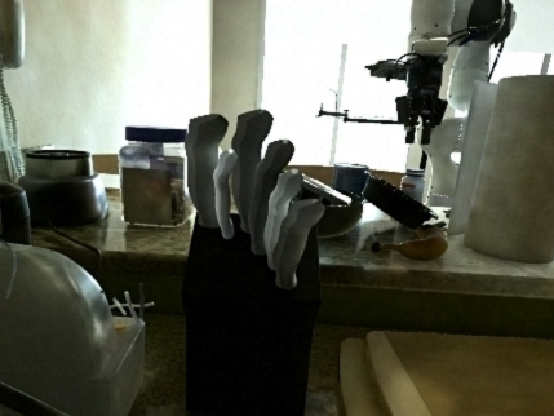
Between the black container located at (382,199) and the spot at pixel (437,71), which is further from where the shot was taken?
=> The spot at pixel (437,71) is further away.
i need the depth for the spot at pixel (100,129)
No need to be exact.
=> 134 cm or so.
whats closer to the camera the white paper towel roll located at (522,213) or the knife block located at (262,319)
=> Going with the knife block.
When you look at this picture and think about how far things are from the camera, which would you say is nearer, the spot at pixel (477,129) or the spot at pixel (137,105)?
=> The spot at pixel (477,129) is closer.
